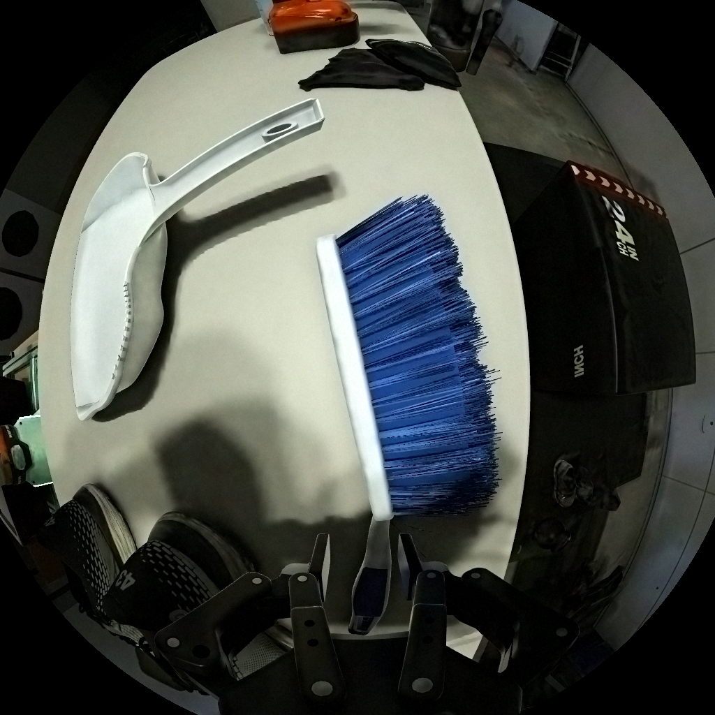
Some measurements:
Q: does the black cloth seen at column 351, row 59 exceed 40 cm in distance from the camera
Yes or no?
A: No.
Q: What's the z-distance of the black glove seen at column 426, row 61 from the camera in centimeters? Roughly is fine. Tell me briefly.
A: About 15 cm.
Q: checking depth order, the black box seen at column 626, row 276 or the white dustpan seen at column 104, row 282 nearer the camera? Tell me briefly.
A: The white dustpan is the nearer one.
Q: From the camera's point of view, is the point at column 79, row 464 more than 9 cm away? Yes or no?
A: Yes.
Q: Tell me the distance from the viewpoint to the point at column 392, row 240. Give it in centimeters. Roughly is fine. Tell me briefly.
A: Depth: 12 cm.
